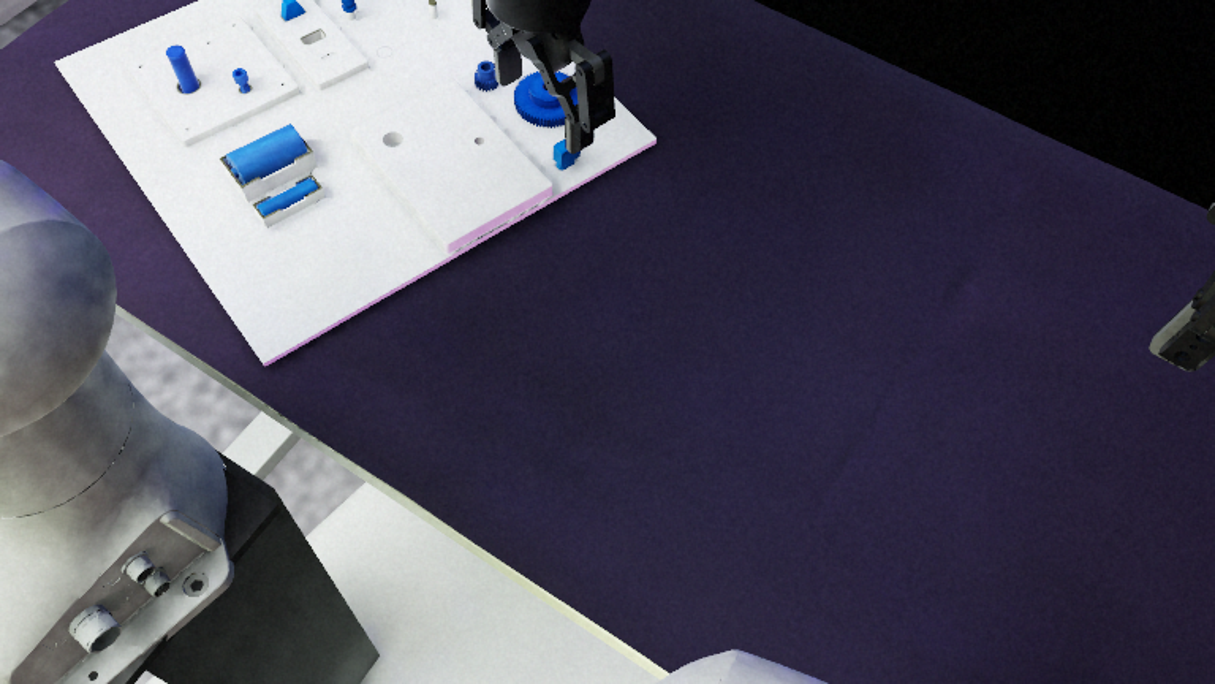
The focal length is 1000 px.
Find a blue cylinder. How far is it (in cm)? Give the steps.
Position in the image: (179, 53)
Edge pixels: (172, 46), (193, 91)
Span in the image = sqrt((193 - 172)**2 + (91 - 46)**2) = 50 px
True span ~ 4.1 cm
Distance = focal length * true span / span in the image = 1000 * 4.1 / 50 = 82.0 cm
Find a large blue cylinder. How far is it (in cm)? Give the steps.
Position in the image: (257, 159)
Edge pixels: (232, 172), (301, 137)
Span in the image = sqrt((301 - 232)**2 + (172 - 137)**2) = 77 px
True span ~ 6.2 cm
Distance = focal length * true span / span in the image = 1000 * 6.2 / 77 = 80.5 cm
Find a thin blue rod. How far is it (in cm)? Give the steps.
Position in the image: (296, 195)
Edge pixels: (260, 212), (316, 184)
Span in the image = sqrt((316 - 260)**2 + (212 - 184)**2) = 63 px
True span ~ 5.0 cm
Distance = focal length * true span / span in the image = 1000 * 5.0 / 63 = 79.4 cm
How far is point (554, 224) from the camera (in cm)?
83.3
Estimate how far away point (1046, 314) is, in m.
0.81
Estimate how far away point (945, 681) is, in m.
0.66
